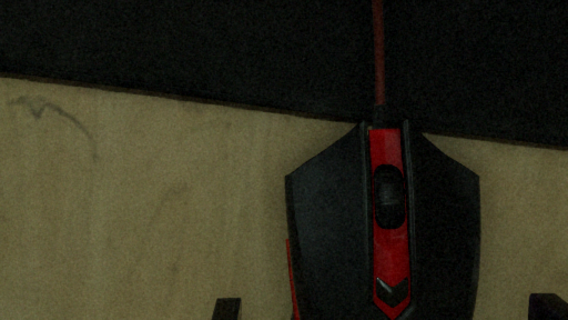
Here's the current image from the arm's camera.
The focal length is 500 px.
What is the depth value of the red mouse cable located at (377, 35)?
1) 8.0 cm
2) 17.4 cm
3) 1.7 cm
4) 3.7 cm
2
Which lies at the greater depth: pixel (199, 229) or pixel (389, 288)?
1) pixel (199, 229)
2) pixel (389, 288)
1
Checking: how far is pixel (231, 103) from my camera right now?
1) 12.1 cm
2) 29.2 cm
3) 45.4 cm
4) 18.8 cm
4
Not the pixel distance, the real one: how far is pixel (327, 189) from the red mouse cable located at (377, 35)?
1) 3.8 cm
2) 2.6 cm
3) 5.6 cm
4) 1.8 cm
3
